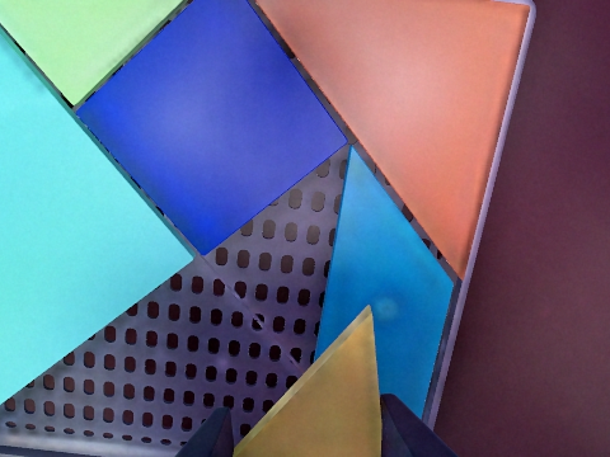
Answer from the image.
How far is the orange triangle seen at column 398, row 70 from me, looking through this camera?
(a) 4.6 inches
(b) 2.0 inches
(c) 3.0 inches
(a) 4.6 inches
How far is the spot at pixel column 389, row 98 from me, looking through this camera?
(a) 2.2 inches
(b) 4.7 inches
(b) 4.7 inches
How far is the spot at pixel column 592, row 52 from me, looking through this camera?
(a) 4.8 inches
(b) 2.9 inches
(a) 4.8 inches
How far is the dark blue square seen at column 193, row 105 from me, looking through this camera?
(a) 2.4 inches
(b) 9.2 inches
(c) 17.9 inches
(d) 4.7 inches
(d) 4.7 inches
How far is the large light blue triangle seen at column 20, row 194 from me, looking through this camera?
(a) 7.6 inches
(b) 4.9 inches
(b) 4.9 inches
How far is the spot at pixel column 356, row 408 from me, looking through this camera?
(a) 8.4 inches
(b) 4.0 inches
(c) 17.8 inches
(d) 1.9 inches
(b) 4.0 inches
